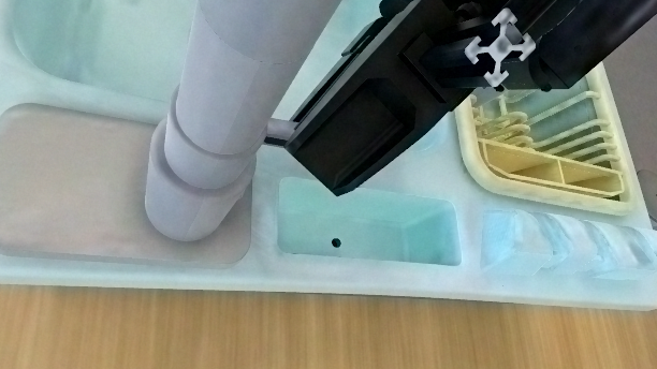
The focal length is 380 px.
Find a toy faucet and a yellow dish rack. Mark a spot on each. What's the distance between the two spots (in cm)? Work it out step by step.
Toy faucet: pixel (53, 209), depth ~ 12.2 cm
Yellow dish rack: pixel (501, 172), depth ~ 20.3 cm
Difference in the image plane ~ 19.1 cm
Depth difference = 20.3 - 12.2 = 8.1 cm
Total distance = sqrt(difference in the image plane**2 + depth difference**2) = sqrt(19.1**2 + 8.1**2) = 20.7 cm
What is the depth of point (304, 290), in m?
0.160
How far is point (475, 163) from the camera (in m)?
0.198
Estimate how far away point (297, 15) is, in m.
0.047
